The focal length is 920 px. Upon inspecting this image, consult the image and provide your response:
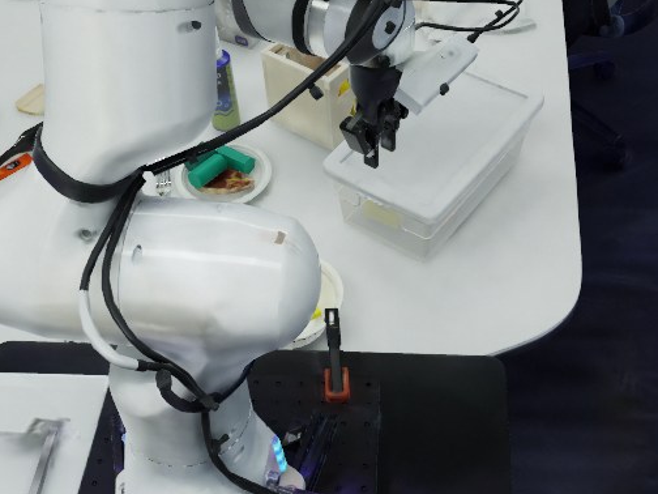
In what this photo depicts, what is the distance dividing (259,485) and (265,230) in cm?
29.6

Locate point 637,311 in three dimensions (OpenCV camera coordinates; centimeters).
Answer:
(75.4, 15.7, 220.0)

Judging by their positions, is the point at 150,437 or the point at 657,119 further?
the point at 657,119

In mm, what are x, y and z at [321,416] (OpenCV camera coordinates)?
(-7, 181, 990)

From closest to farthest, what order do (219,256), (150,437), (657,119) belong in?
(219,256) → (150,437) → (657,119)

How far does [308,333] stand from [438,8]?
0.792 m

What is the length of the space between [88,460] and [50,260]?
0.432 meters

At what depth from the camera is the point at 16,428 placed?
1.027m

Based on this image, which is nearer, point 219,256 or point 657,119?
point 219,256

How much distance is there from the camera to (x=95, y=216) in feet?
2.054

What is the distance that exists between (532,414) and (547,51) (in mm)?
814

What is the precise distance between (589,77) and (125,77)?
2.467 metres

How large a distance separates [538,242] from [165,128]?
0.884 m

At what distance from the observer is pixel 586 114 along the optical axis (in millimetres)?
2524

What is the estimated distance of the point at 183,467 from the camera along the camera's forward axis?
79.3 cm

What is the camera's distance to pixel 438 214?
4.114 ft

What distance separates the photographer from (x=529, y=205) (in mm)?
1422

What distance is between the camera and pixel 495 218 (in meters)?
1.407

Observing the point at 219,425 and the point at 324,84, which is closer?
the point at 219,425

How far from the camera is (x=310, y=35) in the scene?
0.983 m

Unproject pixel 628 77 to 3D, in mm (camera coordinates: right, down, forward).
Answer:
(933, -527, 2808)

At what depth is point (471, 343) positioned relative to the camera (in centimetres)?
125.3

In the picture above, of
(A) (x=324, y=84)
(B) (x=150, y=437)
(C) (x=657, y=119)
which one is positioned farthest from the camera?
(C) (x=657, y=119)
